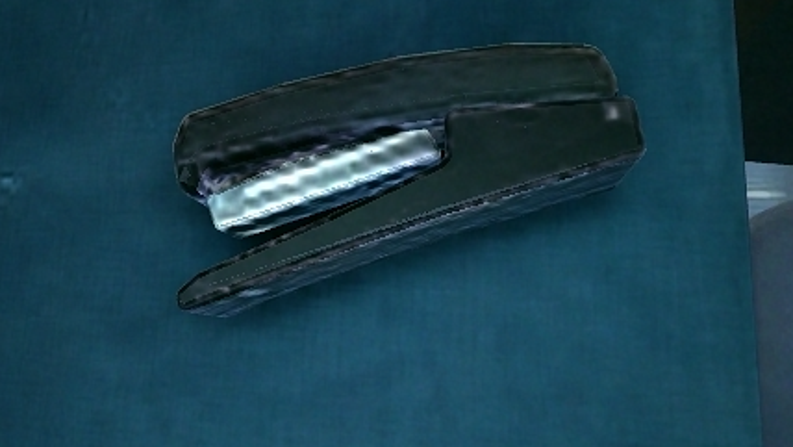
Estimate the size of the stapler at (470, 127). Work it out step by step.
Actual span ≈ 10.7 cm
Edges: (211, 214), (616, 79)
Apparent span = √((616 − 211)² + (214 − 79)²) = 427 px
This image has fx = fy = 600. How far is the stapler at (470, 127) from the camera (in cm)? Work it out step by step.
Distance from the camera = focal length × actual span / apparent span = 600 × 10.7 / 427 = 15.0 cm
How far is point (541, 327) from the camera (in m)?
0.161
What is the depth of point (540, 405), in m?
0.157
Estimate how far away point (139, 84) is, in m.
0.207
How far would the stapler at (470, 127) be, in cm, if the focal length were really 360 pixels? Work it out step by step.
Distance from the camera = focal length × actual span / apparent span = 360 × 10.7 / 427 = 9.0 cm
